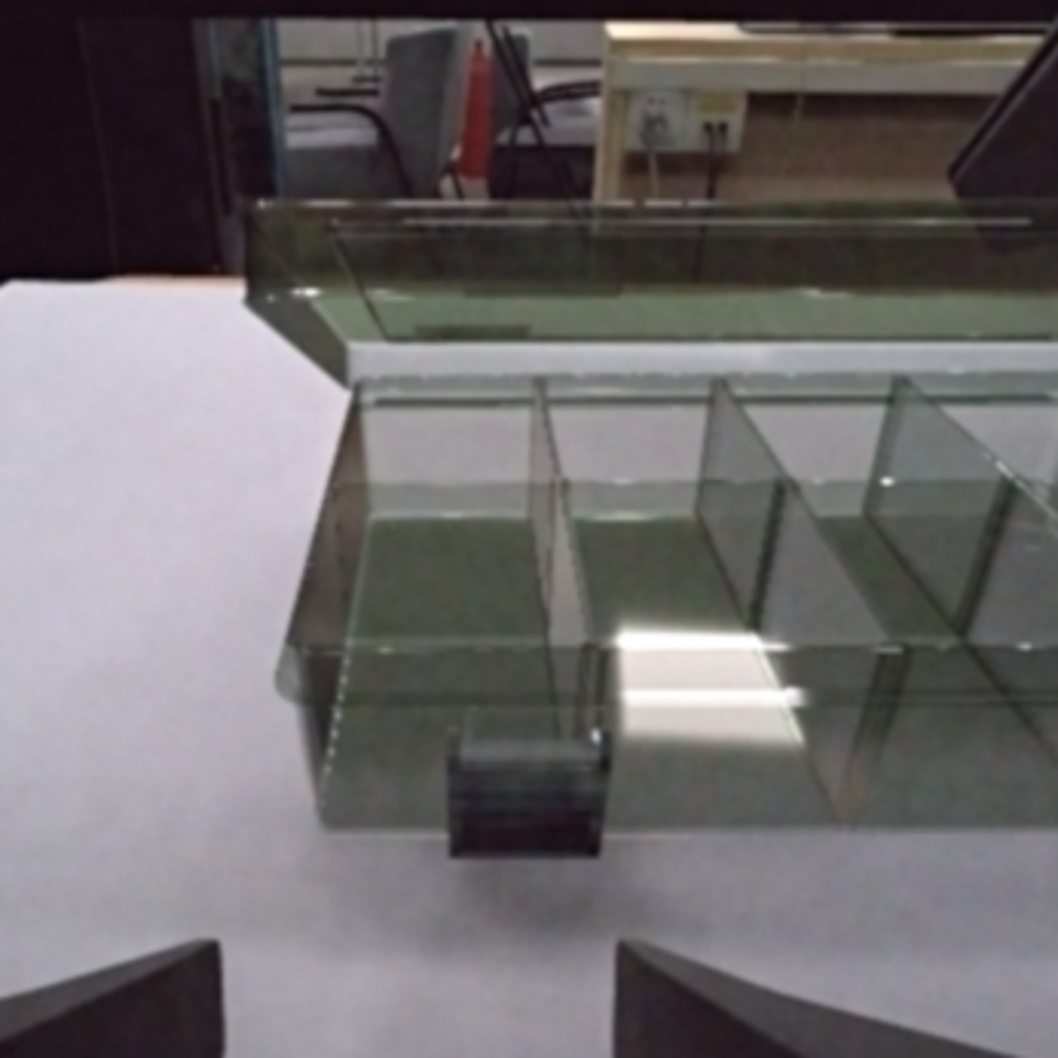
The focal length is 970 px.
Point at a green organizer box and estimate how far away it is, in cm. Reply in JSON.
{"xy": [738, 631], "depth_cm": 22.4}
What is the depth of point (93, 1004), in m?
0.07
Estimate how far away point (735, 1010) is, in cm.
6.8
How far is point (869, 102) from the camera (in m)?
1.45
